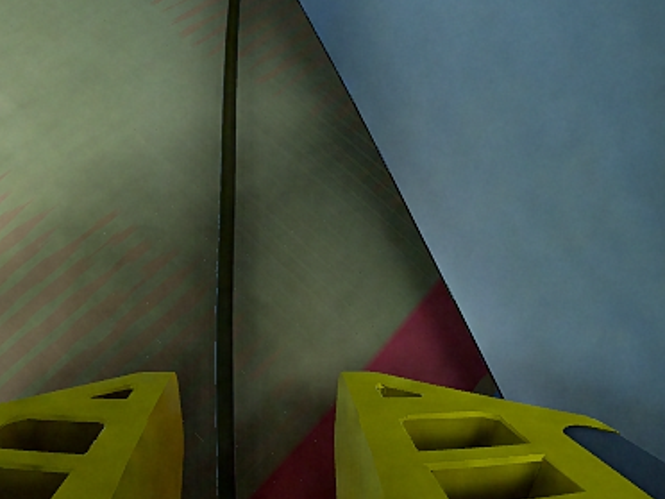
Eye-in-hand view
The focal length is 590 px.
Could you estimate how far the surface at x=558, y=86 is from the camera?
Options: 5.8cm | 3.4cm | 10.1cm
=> 5.8cm
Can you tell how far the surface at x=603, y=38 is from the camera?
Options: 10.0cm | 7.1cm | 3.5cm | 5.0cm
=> 5.0cm
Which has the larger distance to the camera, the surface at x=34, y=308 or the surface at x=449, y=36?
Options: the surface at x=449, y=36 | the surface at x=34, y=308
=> the surface at x=34, y=308
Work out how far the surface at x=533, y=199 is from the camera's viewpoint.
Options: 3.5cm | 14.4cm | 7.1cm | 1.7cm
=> 7.1cm
